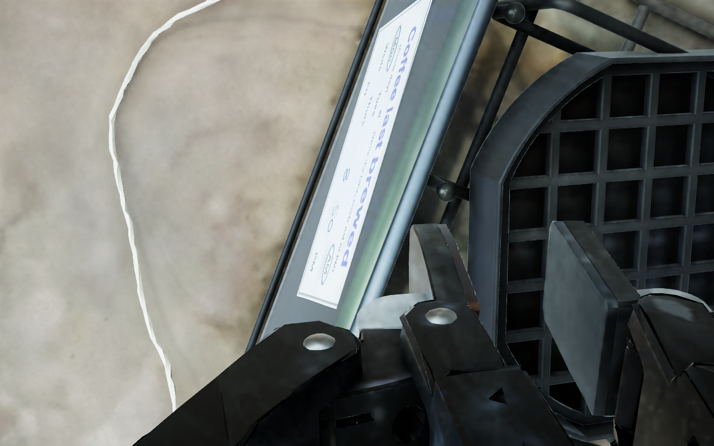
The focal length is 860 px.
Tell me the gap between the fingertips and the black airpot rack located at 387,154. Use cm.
Approx. 7 cm
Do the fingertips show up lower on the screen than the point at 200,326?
No
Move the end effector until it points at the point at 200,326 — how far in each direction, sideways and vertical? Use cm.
8 cm to the left / 8 cm down
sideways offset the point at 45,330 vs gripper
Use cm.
13 cm to the left
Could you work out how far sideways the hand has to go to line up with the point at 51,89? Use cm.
12 cm to the left
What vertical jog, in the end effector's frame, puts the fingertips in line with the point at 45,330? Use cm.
8 cm down
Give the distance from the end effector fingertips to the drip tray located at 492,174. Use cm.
Approx. 5 cm
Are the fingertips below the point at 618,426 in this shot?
No
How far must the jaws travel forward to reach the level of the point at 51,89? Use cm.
Approx. 13 cm
